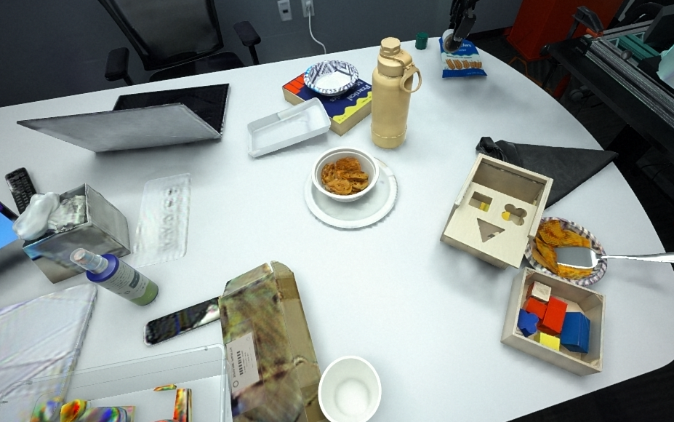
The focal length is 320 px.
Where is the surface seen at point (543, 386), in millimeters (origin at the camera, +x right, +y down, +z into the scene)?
(343, 291, 533)

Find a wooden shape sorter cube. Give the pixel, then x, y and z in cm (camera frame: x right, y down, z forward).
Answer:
(459, 228), at (21.3, 3.0, 56.0)

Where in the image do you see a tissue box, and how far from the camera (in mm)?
[44,240], 610 mm

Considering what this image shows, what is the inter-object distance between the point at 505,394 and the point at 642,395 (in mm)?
1045

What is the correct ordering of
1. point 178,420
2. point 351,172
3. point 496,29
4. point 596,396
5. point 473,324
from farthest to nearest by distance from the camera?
point 496,29 > point 596,396 > point 351,172 > point 473,324 > point 178,420

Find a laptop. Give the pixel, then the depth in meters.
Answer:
(146, 109), 0.691 meters

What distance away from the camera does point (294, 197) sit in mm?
785

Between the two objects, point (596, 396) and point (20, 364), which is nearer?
point (20, 364)

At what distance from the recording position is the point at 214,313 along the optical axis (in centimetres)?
63.7

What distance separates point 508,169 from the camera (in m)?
0.614

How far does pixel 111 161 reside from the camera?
2.948ft

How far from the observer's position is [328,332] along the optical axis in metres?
0.607

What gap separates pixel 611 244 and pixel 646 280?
0.084 meters

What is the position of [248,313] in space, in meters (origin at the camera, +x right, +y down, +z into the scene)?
(-0.154, 0.179, 0.573)

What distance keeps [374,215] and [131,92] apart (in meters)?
0.918

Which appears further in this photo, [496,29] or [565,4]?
[496,29]

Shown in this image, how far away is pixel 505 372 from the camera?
549mm

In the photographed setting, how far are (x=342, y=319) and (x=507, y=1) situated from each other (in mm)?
2548

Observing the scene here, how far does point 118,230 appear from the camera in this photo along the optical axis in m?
0.718

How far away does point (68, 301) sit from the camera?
67.0 centimetres
